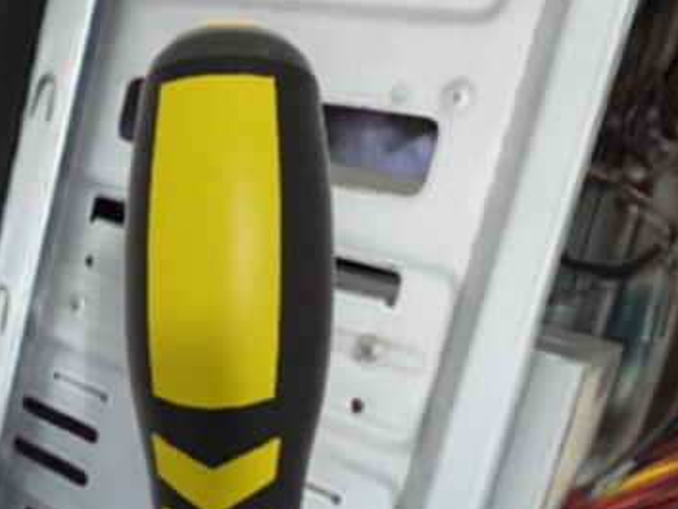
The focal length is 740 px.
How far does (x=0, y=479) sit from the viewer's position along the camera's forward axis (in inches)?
7.44

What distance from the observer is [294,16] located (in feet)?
0.549

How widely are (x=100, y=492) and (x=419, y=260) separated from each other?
98 millimetres

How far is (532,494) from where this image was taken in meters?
0.142

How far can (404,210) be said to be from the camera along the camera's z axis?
15.4 cm

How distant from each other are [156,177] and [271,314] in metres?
0.024

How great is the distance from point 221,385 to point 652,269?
219 millimetres

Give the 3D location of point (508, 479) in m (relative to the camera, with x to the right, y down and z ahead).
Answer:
(0.030, 0.042, 0.144)

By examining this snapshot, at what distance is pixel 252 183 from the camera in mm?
94

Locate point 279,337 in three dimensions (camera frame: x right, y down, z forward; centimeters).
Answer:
(-0.8, 1.1, 9.3)

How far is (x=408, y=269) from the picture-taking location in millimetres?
153

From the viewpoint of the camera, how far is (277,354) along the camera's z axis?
0.093m

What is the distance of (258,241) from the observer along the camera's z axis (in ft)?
0.304

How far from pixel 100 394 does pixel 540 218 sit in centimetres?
11.1

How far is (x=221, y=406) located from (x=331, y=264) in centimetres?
2.6

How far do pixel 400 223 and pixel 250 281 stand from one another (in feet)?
0.221

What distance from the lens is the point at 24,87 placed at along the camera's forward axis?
0.593 ft

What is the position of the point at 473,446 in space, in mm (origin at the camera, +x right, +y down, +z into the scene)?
(23, 35, 138)
